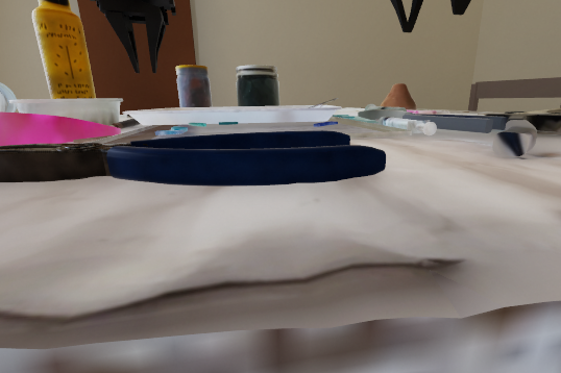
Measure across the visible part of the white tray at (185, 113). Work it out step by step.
True size ≈ 25.0 cm
Edge pixels: (132, 117), (334, 113)
Size in pixels = √((334 - 132)² + (117 - 113)²) = 202 px
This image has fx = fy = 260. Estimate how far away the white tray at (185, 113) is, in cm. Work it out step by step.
Depth = focal length × true size / size in pixels = 260 × 25.0 / 202 = 32.2 cm
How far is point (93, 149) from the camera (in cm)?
12.0
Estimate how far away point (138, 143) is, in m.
0.132
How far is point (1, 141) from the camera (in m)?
0.192
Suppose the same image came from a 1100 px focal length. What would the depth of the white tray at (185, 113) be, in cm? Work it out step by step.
Depth = focal length × true size / size in pixels = 1100 × 25.0 / 202 = 136.1 cm
